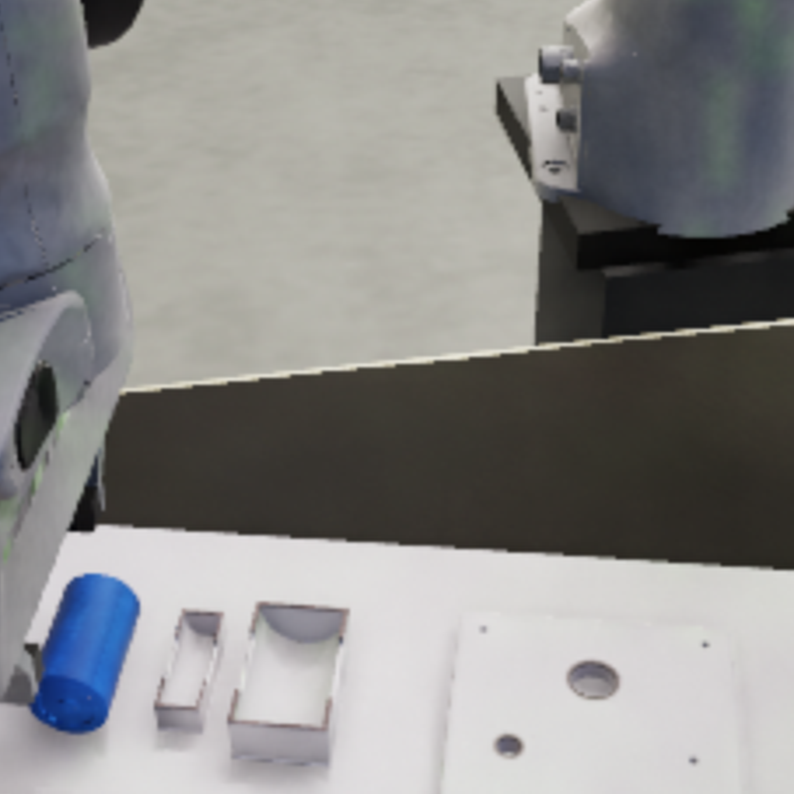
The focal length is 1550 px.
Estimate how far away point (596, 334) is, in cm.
91.0
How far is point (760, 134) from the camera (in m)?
0.847
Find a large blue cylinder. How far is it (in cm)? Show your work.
Location: (89, 687)
Endpoints: (60, 730), (108, 577)
Size in pixels = √((108 − 60)² + (730 − 577)²) = 160 px
Real size ≈ 6.4 cm
Distance from the camera = focal length × real size / size in pixels = 1550 × 6.4 / 160 = 62.0 cm
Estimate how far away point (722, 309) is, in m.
0.903
